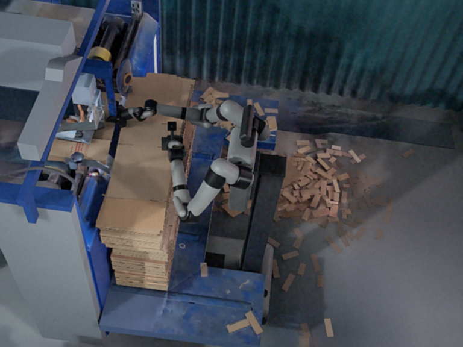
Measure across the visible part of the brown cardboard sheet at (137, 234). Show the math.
Actual size ~ 27.2 cm
Edges: (100, 233), (162, 235)
Size in pixels = sqrt((162 - 100)**2 + (235 - 233)**2) = 62 px
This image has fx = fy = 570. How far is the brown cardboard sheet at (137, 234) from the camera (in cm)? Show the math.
Depth = focal length * actual size / size in pixels = 570 * 27.2 / 62 = 250.1 cm
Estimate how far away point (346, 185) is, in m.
4.031
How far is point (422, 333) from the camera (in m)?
3.414
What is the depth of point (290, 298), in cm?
348.1
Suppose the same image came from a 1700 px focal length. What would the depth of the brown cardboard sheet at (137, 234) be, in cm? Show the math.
Depth = focal length * actual size / size in pixels = 1700 * 27.2 / 62 = 745.8 cm
